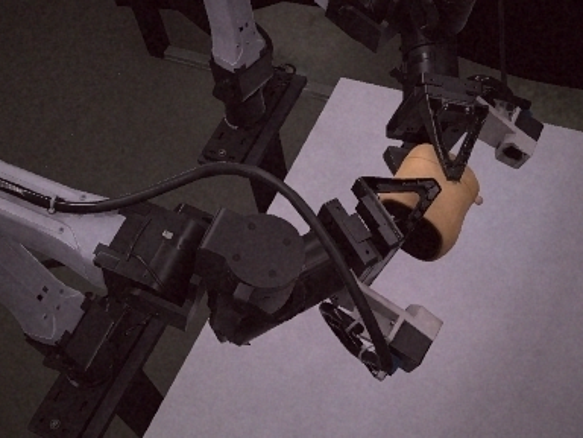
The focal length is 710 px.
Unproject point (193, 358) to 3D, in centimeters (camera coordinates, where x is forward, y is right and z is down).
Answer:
(95.0, -13.0, 18.5)

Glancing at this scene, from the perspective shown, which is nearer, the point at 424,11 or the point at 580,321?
the point at 424,11

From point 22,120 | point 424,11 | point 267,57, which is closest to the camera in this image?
point 424,11

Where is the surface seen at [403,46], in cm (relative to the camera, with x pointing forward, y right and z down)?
(72.8, 11.5, -17.7)

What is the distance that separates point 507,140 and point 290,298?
0.286m

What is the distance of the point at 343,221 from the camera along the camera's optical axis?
566mm

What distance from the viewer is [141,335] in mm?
964

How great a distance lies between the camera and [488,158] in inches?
42.37

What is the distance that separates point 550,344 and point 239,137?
0.557 meters

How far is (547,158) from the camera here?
1062 millimetres

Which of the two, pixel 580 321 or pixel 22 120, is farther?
pixel 22 120

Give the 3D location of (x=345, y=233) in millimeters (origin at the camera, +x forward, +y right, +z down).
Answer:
(562, 43, 11)

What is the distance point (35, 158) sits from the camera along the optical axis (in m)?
2.225

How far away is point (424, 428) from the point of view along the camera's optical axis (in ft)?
2.810

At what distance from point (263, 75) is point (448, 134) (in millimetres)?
427

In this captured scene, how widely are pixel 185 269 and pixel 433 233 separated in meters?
0.214

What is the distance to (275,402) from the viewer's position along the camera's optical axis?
0.900 m

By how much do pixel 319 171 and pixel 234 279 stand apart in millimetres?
636

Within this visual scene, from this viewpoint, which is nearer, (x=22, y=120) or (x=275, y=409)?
(x=275, y=409)

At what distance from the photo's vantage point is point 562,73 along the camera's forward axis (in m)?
2.082

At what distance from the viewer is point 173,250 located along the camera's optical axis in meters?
0.554

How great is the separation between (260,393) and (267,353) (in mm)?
55

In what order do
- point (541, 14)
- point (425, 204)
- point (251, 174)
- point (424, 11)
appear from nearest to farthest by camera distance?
point (251, 174)
point (425, 204)
point (424, 11)
point (541, 14)
